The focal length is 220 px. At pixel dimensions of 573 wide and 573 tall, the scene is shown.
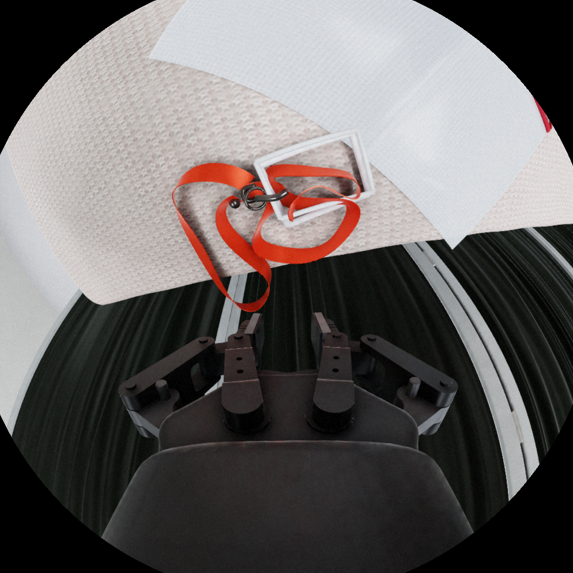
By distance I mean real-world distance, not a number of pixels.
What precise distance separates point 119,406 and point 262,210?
461mm

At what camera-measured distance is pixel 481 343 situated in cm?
19.7

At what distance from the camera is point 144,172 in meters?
0.13

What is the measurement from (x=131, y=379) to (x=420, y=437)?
28.7 centimetres

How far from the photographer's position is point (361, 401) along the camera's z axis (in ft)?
0.20

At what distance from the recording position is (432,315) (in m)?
0.28

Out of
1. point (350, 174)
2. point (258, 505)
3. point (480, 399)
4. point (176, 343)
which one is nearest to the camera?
point (258, 505)

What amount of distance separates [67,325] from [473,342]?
0.89 m

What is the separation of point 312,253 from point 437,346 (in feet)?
0.76

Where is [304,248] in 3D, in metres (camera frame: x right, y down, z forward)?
(0.016, -0.033, 0.184)

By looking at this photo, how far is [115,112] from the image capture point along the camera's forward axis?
9.3cm

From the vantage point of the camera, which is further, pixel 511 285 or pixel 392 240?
pixel 511 285

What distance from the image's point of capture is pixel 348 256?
0.47m

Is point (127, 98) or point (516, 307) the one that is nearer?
point (127, 98)

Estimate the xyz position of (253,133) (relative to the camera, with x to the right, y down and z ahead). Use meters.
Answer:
(-0.022, -0.106, 0.122)

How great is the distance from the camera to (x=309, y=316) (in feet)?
1.35

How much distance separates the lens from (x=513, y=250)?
1.045 feet

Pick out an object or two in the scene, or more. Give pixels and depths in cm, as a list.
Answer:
- orange lanyard (256, 192): 14.0 cm
